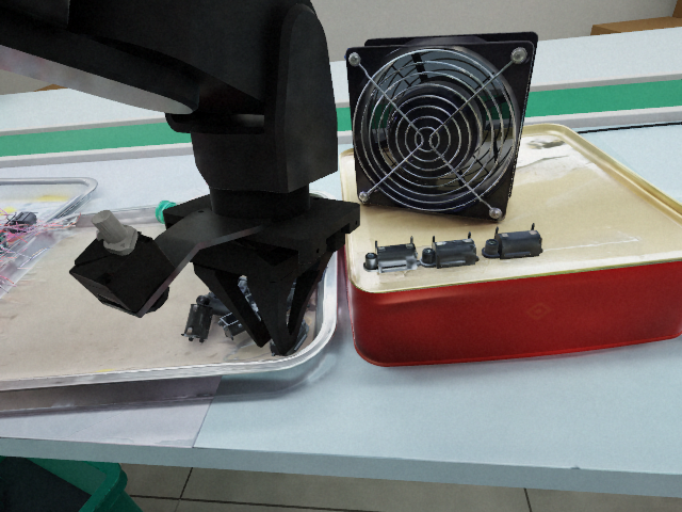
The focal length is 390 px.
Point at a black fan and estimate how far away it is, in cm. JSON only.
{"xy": [467, 137], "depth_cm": 26.8}
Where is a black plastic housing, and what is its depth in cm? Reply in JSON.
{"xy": [201, 328], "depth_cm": 30.0}
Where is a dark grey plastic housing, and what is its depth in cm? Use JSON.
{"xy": [456, 251], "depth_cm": 25.1}
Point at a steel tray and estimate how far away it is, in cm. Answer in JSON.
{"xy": [329, 282], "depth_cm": 32.0}
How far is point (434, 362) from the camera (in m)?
0.268
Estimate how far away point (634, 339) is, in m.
0.263
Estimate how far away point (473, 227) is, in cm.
29.0
